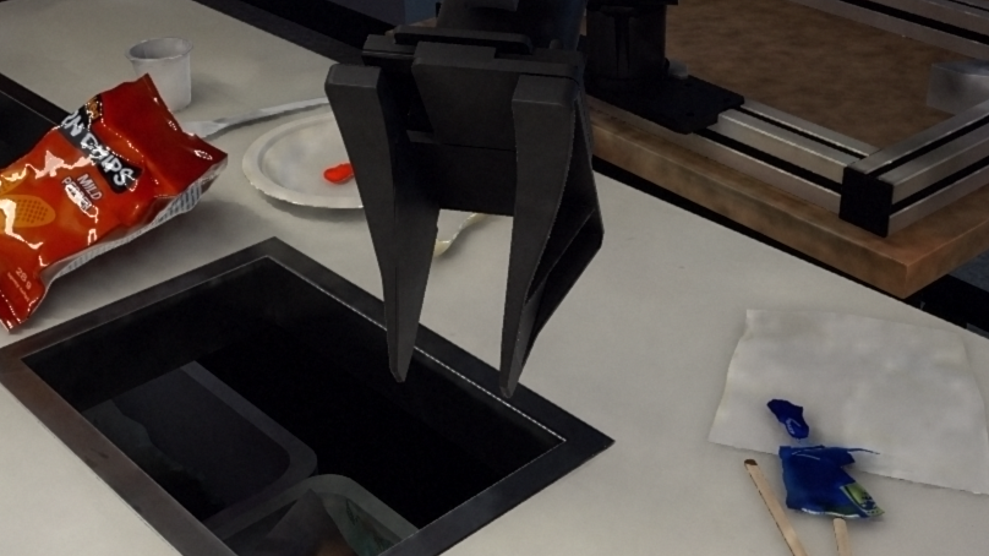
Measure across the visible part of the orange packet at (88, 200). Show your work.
True span ≈ 7.7 cm
Opposite edges: (45, 135), (119, 246)
Span in pixels = sqrt((119 - 45)^2 + (246 - 135)^2) = 133 px
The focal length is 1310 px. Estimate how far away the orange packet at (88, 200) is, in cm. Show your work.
Depth = focal length * true span / span in pixels = 1310 * 7.7 / 133 = 75.8 cm
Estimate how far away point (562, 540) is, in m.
0.567
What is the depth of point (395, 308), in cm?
49.7
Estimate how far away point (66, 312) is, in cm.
73.5
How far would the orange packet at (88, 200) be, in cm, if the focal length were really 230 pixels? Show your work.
Depth = focal length * true span / span in pixels = 230 * 7.7 / 133 = 13.3 cm
